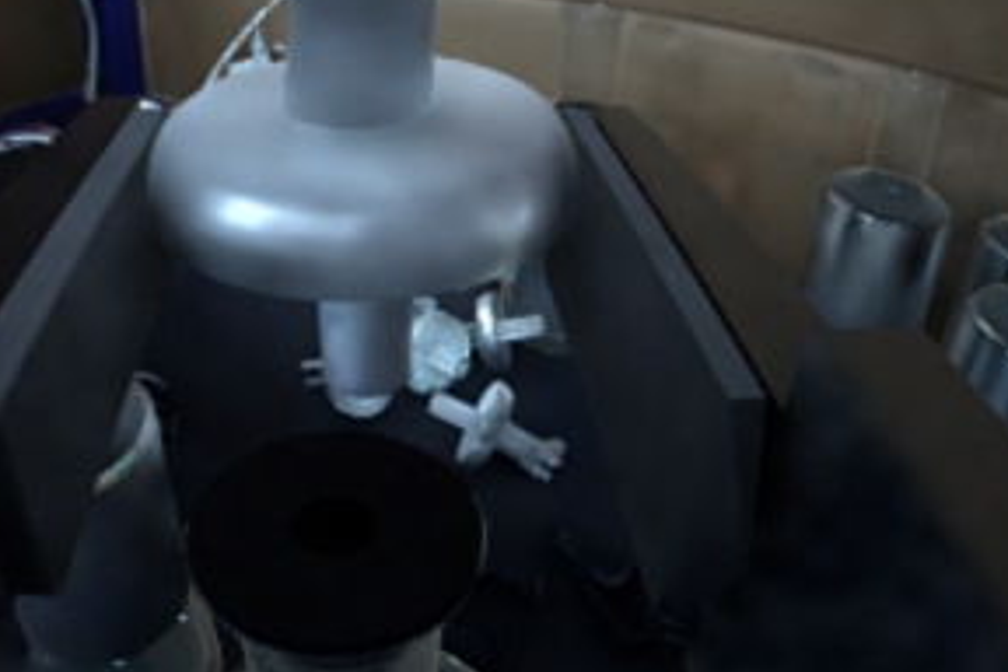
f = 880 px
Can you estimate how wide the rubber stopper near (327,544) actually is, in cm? Looks like 3.3 cm.
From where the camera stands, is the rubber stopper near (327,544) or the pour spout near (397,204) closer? Should be the pour spout.
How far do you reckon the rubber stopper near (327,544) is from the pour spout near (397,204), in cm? I get 5.9 cm.
